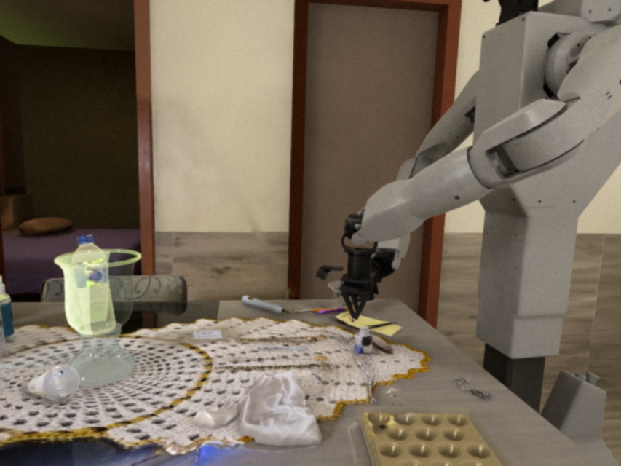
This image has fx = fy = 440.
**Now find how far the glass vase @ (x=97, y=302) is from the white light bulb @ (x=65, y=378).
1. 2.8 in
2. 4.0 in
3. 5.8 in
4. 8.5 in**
3

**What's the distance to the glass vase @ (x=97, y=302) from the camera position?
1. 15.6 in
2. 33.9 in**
2

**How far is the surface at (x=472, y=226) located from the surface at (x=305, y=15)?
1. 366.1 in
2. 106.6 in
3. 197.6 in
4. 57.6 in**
4

